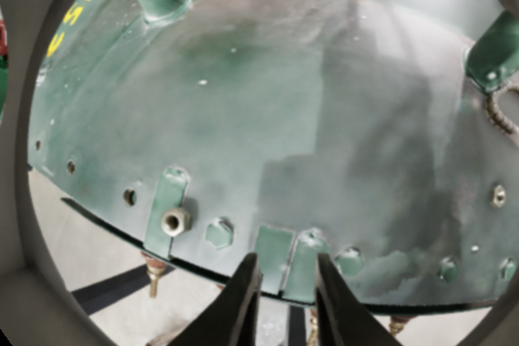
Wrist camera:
The metal hex nut at 172,232, the metal link band at 498,119: which is nearer to the fingertips? Reply in plain English.
Answer: The metal hex nut is the closer one.
does the gripper need to shift left to line up with the surface at 310,126
Answer yes or no.
Answer: no
The surface at 493,32 — how much sideways and how much up or down to line up? Reply in plain English.
Answer: Needs 16.1 centimeters right and 11.5 centimeters up to point at the surface at 493,32.
I'm aiming for the surface at 176,219: left or right from here? Reply in plain English.
Answer: My answer: left.
Would the surface at 493,32 remain out ahead of the end effector after it moves 10 centimeters forward? Answer yes or no.
Answer: no
